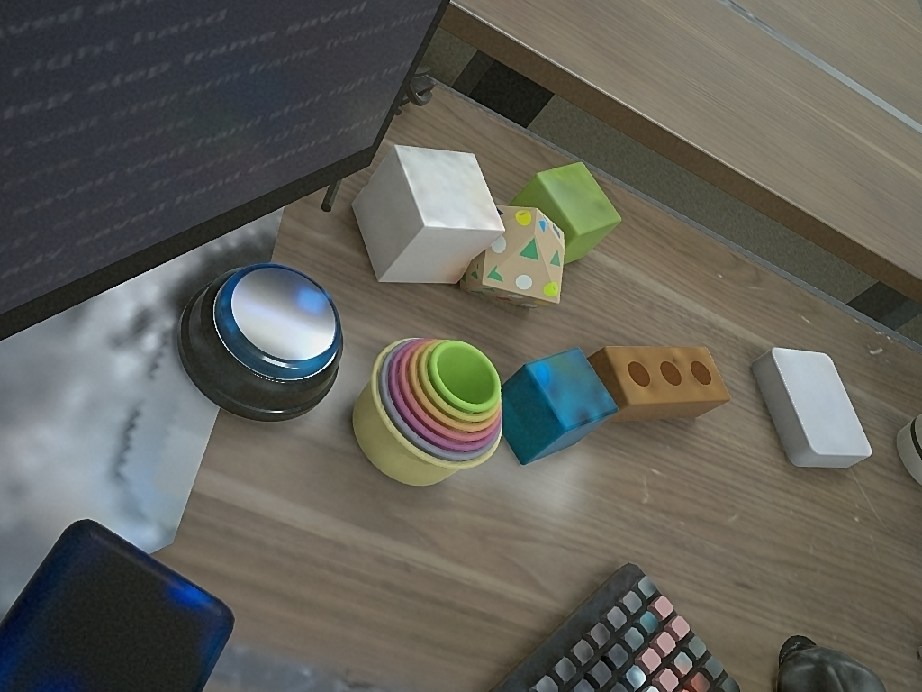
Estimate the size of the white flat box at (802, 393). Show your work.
Real size ≈ 10.2 cm
Opposite edges: (782, 347), (835, 467)
Apparent size = sqrt((835 - 782)^2 + (467 - 347)^2) = 131 px
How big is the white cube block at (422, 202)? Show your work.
Real size ≈ 9.9 cm
Opposite edges: (403, 146), (450, 282)
Apparent size = sqrt((450 - 403)^2 + (282 - 146)^2) = 144 px
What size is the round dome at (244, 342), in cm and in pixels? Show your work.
Real size ≈ 8.8 cm
Opposite edges: (177, 342), (343, 342)
Apparent size = 343 - 177 = 166 px
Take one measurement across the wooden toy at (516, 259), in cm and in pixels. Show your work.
Real size ≈ 6.7 cm
Opposite edges: (506, 301), (531, 207)
Apparent size = sqrt((531 - 506)^2 + (301 - 207)^2) = 97 px
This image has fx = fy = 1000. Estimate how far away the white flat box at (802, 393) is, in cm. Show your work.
Distance = focal length * real size / apparent size = 1000 * 10.2 / 131 = 77.9 cm
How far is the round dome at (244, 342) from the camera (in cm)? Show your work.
Distance = focal length * real size / apparent size = 1000 * 8.8 / 166 = 53.0 cm
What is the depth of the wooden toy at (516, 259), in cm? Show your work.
Distance = focal length * real size / apparent size = 1000 * 6.7 / 97 = 69.1 cm
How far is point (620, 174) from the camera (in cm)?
238.6
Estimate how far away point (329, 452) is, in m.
0.560
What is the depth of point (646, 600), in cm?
60.3
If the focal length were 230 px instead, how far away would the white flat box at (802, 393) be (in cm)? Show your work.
Distance = focal length * real size / apparent size = 230 * 10.2 / 131 = 17.9 cm
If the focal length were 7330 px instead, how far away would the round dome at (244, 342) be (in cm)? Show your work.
Distance = focal length * real size / apparent size = 7330 * 8.8 / 166 = 388.6 cm
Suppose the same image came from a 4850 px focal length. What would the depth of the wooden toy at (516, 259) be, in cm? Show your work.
Distance = focal length * real size / apparent size = 4850 * 6.7 / 97 = 335.0 cm
